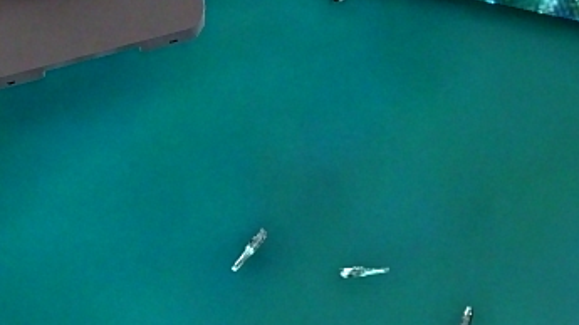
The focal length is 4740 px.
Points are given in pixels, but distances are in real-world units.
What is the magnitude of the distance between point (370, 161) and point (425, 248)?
31 mm

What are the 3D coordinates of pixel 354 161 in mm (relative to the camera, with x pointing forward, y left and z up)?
(1386, -19, 0)

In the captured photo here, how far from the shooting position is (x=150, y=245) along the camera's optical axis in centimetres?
138.1

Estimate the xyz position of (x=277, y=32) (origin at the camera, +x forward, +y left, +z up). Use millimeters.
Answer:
(1396, 3, 38)

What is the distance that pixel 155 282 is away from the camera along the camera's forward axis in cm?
137.8

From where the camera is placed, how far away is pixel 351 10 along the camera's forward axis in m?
1.397

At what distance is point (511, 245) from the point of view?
1379 millimetres

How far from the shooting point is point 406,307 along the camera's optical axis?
4.512ft

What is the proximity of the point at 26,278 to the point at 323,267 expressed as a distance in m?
0.087

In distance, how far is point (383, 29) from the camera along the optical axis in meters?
1.395

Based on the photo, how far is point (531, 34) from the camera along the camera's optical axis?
139.4 cm

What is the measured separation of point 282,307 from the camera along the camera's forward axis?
1376 millimetres

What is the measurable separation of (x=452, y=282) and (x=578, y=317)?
3.8 cm

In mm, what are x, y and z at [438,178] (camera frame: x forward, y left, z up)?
(1384, -44, -5)

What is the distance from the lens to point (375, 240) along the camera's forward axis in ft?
4.528

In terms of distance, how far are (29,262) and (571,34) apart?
0.173 metres
